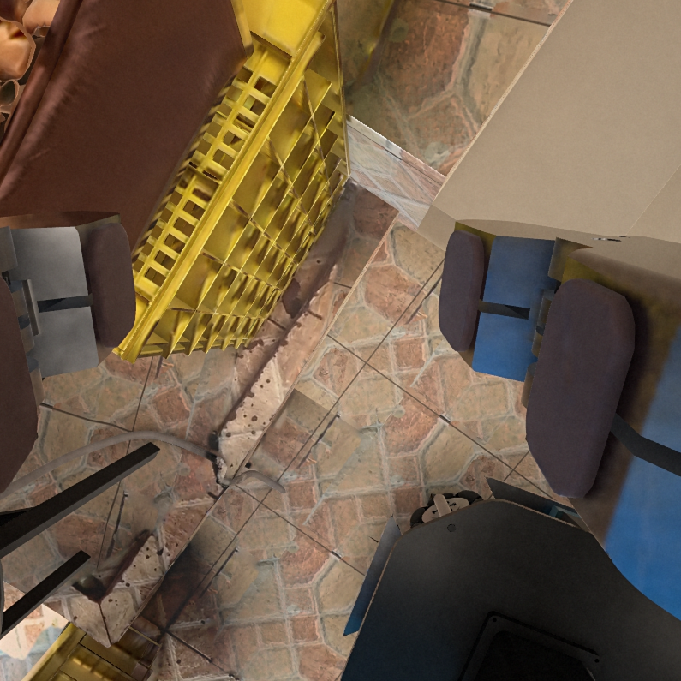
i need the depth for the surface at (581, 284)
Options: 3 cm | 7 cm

7 cm

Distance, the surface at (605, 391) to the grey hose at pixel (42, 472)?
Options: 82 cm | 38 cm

82 cm

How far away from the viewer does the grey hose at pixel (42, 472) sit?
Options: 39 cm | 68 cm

68 cm

